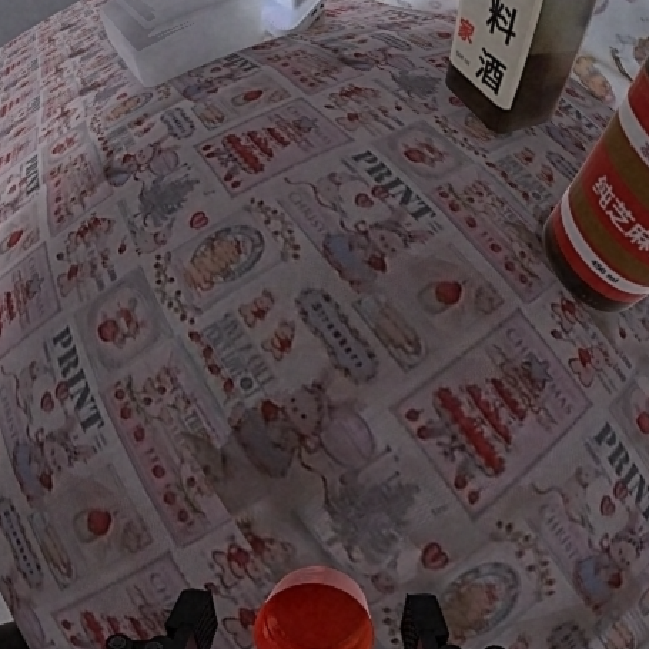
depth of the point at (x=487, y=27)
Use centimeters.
It's roughly 15.7 cm from the lens.

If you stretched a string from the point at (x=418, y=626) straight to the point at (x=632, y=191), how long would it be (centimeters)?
That's roughly 15.1 cm.

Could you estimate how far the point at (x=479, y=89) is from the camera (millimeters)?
Roughly 192 mm.

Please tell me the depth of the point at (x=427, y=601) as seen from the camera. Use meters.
The depth is 0.088 m.

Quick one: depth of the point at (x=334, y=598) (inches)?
Depth: 4.6 in.

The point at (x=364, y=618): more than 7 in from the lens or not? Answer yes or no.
no

